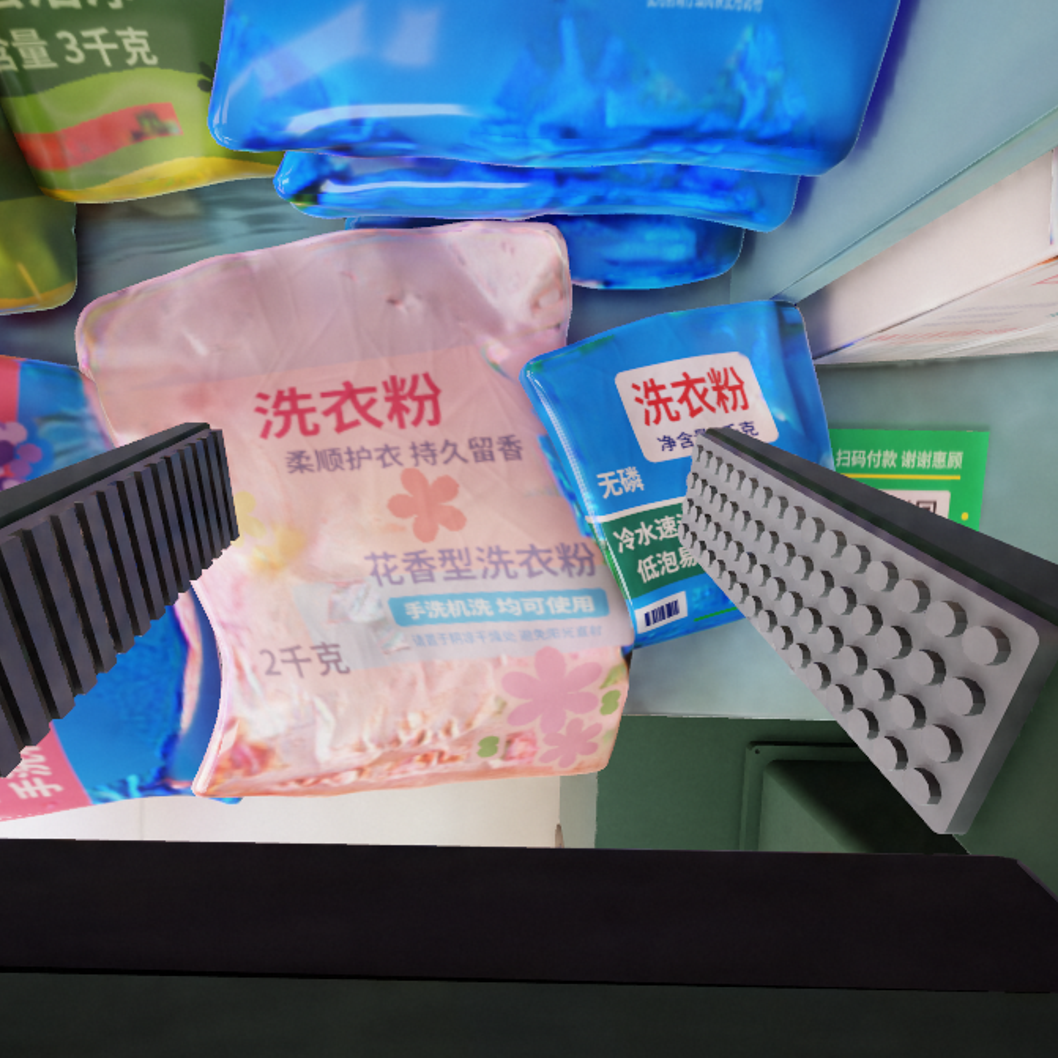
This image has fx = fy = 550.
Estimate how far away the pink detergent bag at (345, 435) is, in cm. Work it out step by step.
True span ≈ 32.9 cm
Endpoints: (310, 236), (407, 789)
Span in the image = sqrt((407 - 310)^2 + (789 - 236)^2) = 561 px
Distance from the camera = focal length * true span / span in the image = 550 * 32.9 / 561 = 32.3 cm
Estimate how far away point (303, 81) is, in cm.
22.1
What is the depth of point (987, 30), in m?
0.19
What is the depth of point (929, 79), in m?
0.21
